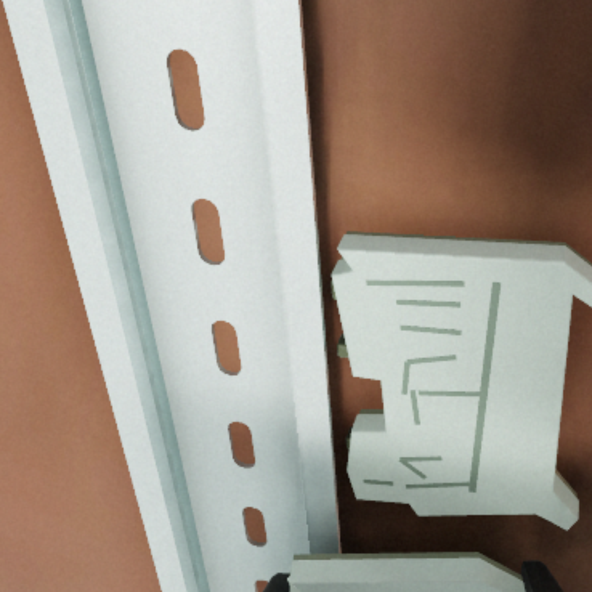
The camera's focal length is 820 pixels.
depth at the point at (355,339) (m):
0.11
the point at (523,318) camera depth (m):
0.10
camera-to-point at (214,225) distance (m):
0.12
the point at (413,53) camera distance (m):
0.10
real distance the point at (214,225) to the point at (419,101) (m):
0.03
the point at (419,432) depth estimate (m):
0.12
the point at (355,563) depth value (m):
0.12
